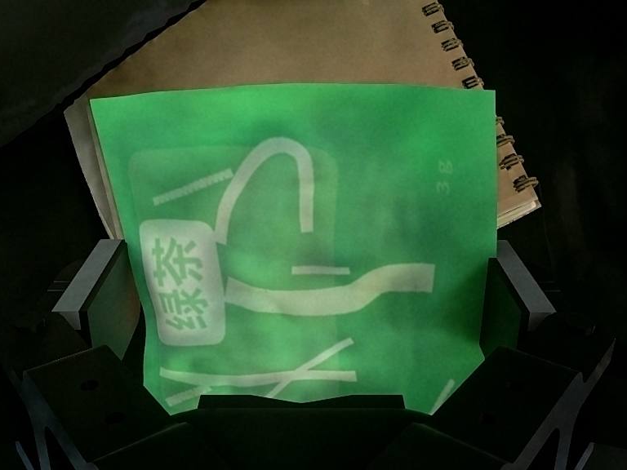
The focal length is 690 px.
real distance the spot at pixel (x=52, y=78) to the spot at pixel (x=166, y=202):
3.4 cm
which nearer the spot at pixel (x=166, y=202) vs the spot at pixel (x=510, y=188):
The spot at pixel (x=166, y=202)
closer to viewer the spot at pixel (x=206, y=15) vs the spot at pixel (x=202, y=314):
The spot at pixel (x=202, y=314)
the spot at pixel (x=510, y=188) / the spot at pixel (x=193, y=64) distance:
12.5 cm
